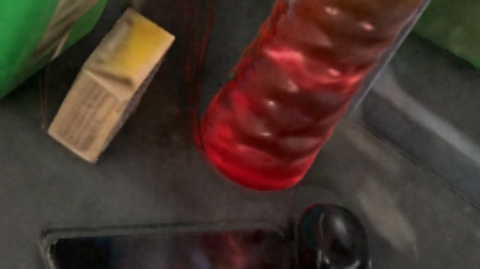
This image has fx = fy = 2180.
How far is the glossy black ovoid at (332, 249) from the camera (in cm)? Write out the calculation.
Real span ≈ 4.7 cm
Edges: (296, 249), (368, 249)
Span in pixels = 368 − 296 = 72 px
Distance from the camera = focal length × real span / span in pixels = 2180 × 4.7 / 72 = 142.3 cm
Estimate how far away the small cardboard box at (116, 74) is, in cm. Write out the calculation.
Real span ≈ 9.6 cm
Edges: (68, 149), (151, 21)
Span in pixels = √((151 − 68)² + (149 − 21)²) = 153 px
Distance from the camera = focal length × real span / span in pixels = 2180 × 9.6 / 153 = 136.8 cm
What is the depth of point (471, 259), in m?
1.467
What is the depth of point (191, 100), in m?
1.448
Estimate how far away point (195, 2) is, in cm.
150.8
